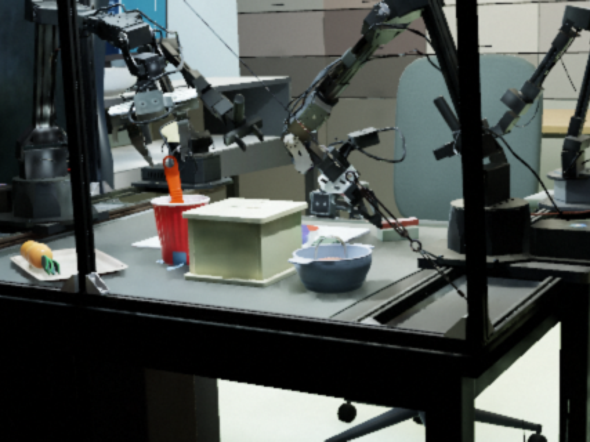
camera-to-orange toy carrot at pixel [43, 257] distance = 1.79 m
pixel [340, 289] ↔ the wooden box at pixel [225, 250] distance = 0.20 m
the blue-grey round container at pixel [325, 276] distance from lens = 1.58 m
the orange toy carrot at pixel [43, 257]–the blue-grey round container at pixel [325, 276] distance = 0.51 m
depth of the wooden box at pixel [225, 250] = 1.67 m
lens-to-pixel [289, 341] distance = 1.40 m
pixel [340, 289] distance from viewpoint = 1.59 m
depth to pixel [143, 256] = 1.91 m
